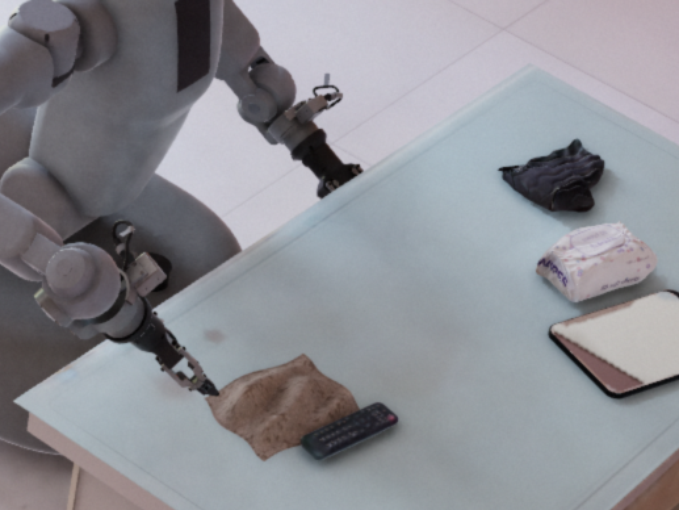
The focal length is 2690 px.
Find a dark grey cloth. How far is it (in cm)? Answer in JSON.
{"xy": [566, 184], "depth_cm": 424.4}
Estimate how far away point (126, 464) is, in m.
3.612
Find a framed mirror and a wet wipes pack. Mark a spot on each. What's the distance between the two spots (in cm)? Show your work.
Framed mirror: at (649, 351), depth ≈ 398.7 cm
Wet wipes pack: at (582, 278), depth ≈ 401.9 cm
Gap across the image ≈ 14.6 cm
Depth gap = 401.9 − 398.7 = 3.2 cm
Distance = √(gap across the image² + depth gap²) = √(14.6² + 3.2²) = 14.9 cm
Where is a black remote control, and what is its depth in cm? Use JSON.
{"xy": [365, 419], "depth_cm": 373.9}
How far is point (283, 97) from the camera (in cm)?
446.6
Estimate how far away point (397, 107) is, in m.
5.183
